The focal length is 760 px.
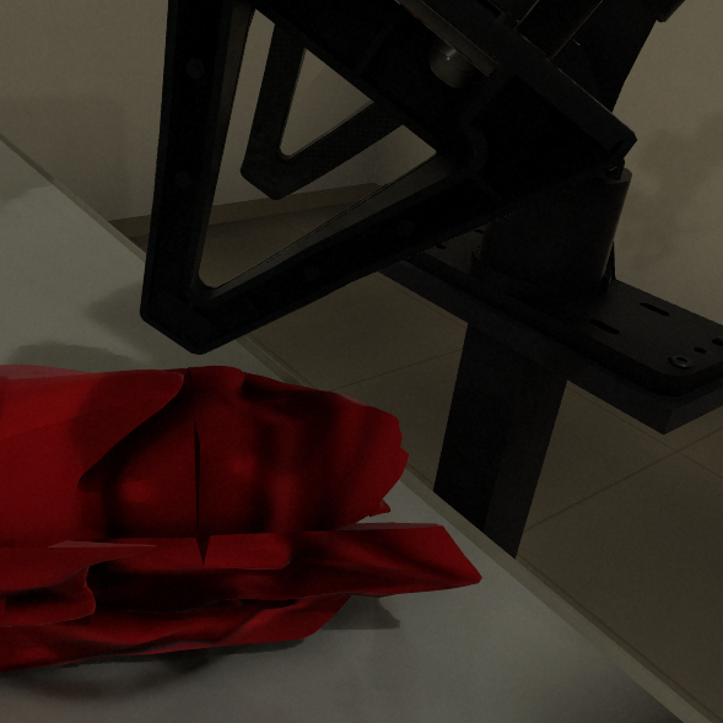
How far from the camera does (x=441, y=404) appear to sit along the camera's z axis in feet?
6.304

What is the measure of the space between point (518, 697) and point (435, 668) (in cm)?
3.0

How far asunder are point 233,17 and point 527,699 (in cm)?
25.2

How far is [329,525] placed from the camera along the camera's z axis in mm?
269

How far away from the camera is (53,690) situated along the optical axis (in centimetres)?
24.9

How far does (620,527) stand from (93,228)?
4.322 ft

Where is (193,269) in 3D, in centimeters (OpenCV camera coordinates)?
(-2.9, -1.6, 12.8)

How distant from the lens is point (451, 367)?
209.0 cm

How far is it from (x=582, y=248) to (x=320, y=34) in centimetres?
27.9

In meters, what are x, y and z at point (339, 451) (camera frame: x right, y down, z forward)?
(-0.009, 0.032, 0.268)

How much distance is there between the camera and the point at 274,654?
10.83 inches

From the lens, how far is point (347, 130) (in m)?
0.212

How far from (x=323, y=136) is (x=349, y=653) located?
0.601 ft

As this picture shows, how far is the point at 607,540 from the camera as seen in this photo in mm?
1561

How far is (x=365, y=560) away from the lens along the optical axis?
0.229 m

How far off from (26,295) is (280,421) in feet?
1.024

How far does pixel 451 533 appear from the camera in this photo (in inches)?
13.55

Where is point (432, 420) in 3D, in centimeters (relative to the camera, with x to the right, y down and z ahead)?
(16.4, 14.2, 185.4)
